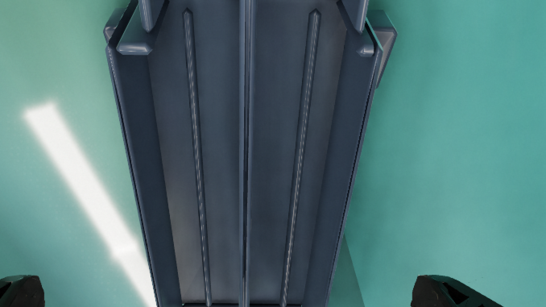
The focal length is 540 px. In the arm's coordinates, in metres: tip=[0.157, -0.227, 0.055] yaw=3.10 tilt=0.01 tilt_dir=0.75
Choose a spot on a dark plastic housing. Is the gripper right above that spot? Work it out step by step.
Dark plastic housing: pixel (233, 182)
Going straight down, the gripper lands at: (231, 153)
Offset right in the picture: about 0.001 m
Offset up in the picture: about -0.009 m
Picture right, in the arm's axes = (cos(yaw), sin(yaw)) = (cos(3.10), sin(3.10)) = (-0.999, 0.042)
Picture up, in the arm's axes = (-sin(yaw), cos(yaw)) = (-0.042, -0.999)
Move = offset right * picture right + offset up * picture up = 0.001 * (-0.999, 0.042) + (-0.009) * (-0.042, -0.999) = (-0.001, 0.009) m
New position = tip + move = (0.157, -0.227) + (-0.001, 0.009) = (0.156, -0.218) m
Length of the move = sqrt((-0.001)^2 + 0.009^2) = 0.009 m
Lined up (within 0.02 m)? 0.009 < 0.02, so yes
